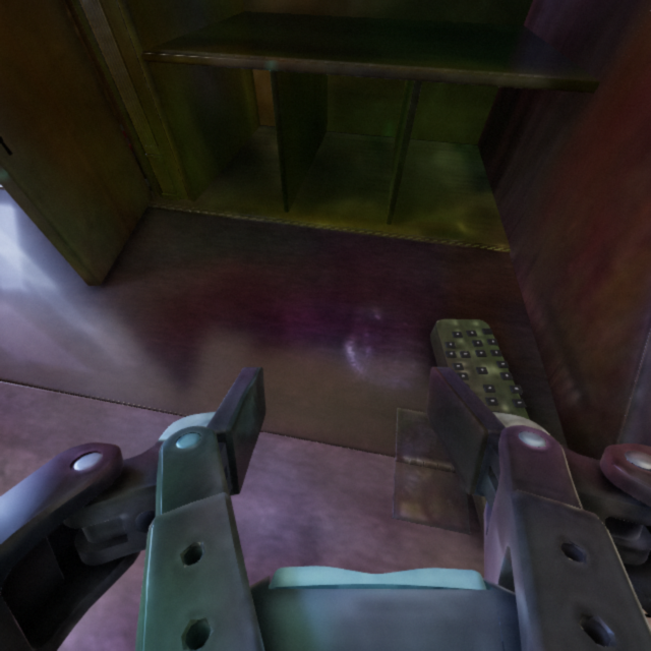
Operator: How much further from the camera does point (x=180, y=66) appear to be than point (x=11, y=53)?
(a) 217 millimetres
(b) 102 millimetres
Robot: b
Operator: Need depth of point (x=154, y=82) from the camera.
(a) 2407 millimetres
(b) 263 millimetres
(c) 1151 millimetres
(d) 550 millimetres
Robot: b
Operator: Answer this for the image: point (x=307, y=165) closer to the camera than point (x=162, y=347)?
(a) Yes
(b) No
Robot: b
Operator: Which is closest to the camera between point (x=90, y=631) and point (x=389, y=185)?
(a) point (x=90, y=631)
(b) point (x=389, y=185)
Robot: a
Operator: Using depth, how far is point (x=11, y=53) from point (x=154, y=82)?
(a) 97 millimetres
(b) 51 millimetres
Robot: a
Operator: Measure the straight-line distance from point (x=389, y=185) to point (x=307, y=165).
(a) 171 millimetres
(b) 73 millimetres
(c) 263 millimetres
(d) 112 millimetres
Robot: d
